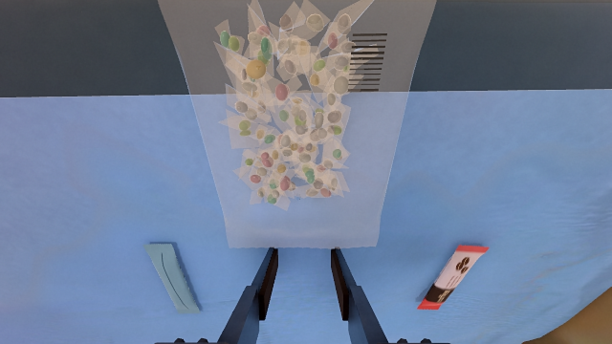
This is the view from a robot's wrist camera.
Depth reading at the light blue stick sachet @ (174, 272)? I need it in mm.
145mm.
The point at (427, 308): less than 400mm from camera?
Yep.
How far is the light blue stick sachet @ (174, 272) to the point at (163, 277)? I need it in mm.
11mm.
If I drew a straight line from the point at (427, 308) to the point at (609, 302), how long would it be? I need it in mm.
153mm.
